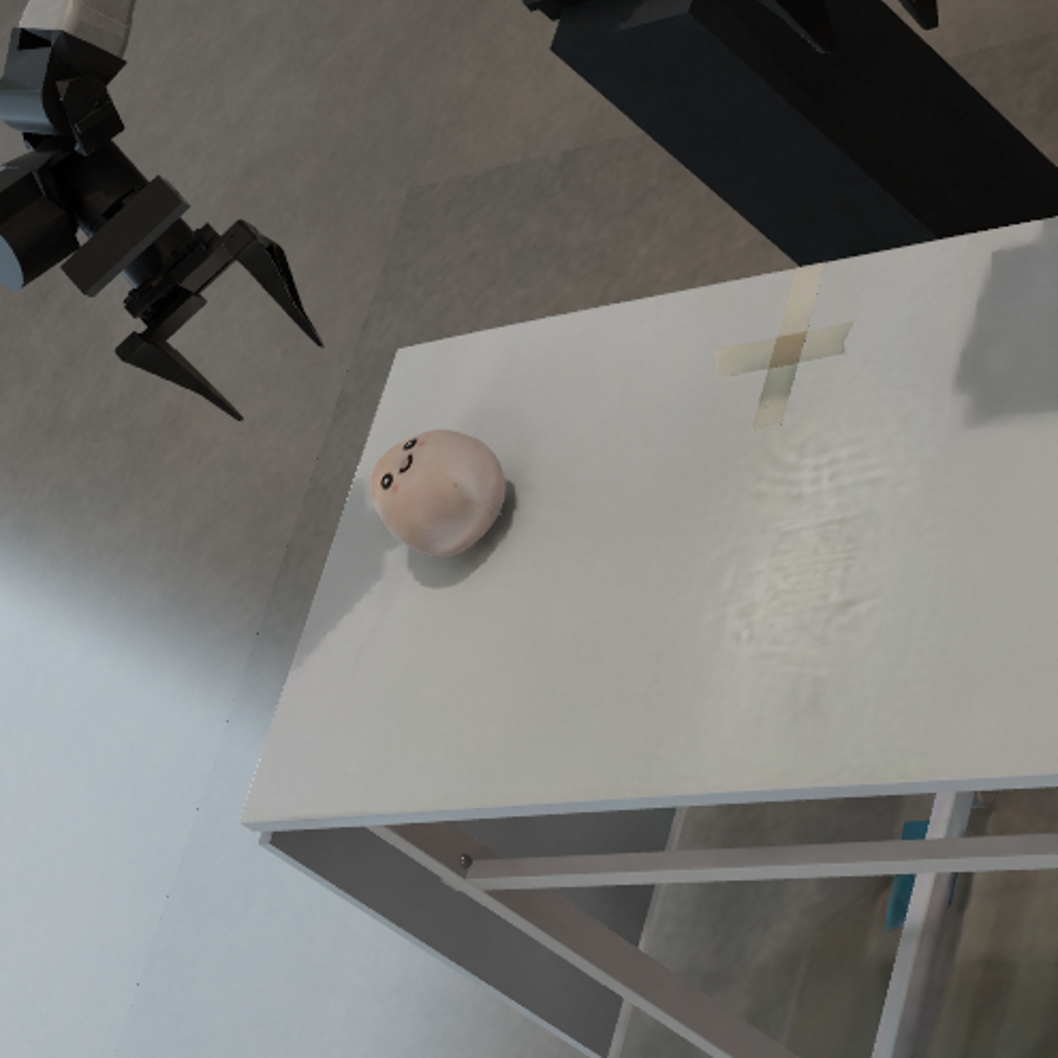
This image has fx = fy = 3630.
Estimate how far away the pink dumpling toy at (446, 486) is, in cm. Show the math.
Physical size ~ 9.1 cm
Opposite edges: (384, 524), (496, 457)
Size in the image = sqrt((496 - 384)**2 + (524 - 457)**2) = 131 px
Distance = focal length * physical size / size in the image = 3630 * 9.1 / 131 = 252.2 cm
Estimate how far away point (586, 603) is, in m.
2.40
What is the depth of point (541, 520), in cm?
248.4
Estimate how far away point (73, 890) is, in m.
3.96
